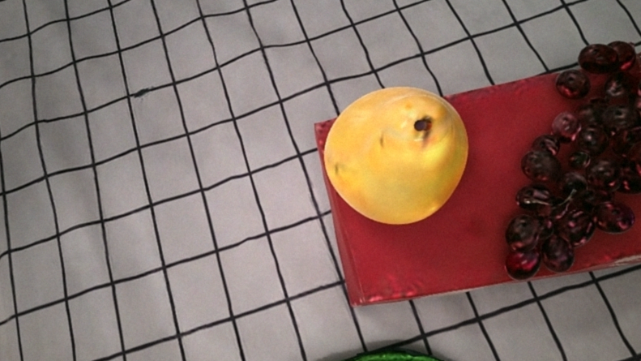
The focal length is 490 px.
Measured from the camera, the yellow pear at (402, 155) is 21.2 centimeters away.
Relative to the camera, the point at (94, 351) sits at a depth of 32.5 centimeters.
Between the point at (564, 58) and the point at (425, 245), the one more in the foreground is the point at (425, 245).
